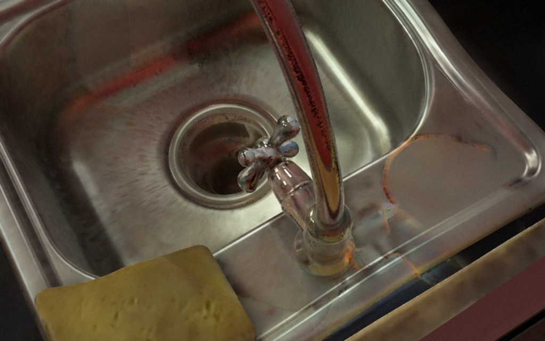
the spot at pixel x=247, y=185 camera distance - 46cm
shallower of the chrome tap handle @ x=261, y=159 and the chrome tap spout @ x=320, y=131 - the chrome tap spout
distance between the chrome tap handle @ x=261, y=159 and the chrome tap spout @ x=320, y=131 - 12cm
viewer distance to the spot at pixel x=79, y=24 - 58cm
the spot at pixel x=124, y=43 observed depth - 63cm
distance from camera to the spot at pixel x=193, y=172 - 67cm
